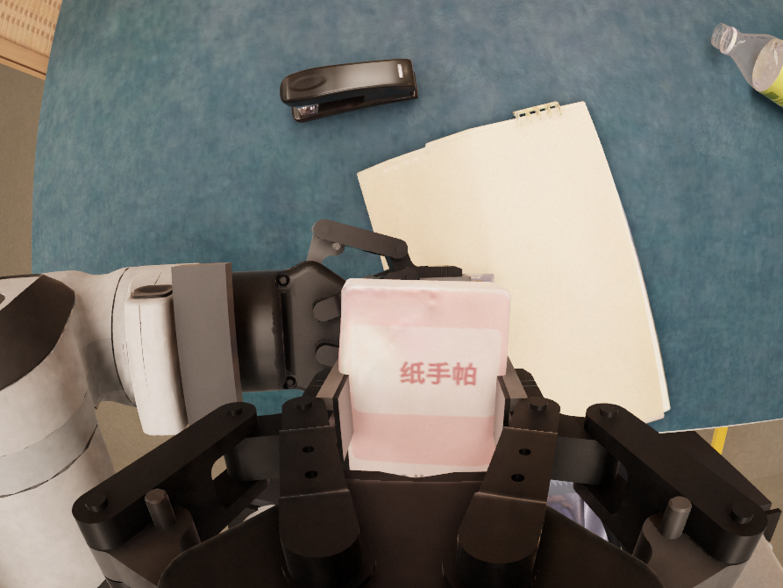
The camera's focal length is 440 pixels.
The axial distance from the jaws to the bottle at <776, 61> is 17.2 cm.
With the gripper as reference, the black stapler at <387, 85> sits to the left.
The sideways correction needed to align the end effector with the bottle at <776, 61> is 32.2 cm right.
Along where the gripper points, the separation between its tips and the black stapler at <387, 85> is 21.8 cm.
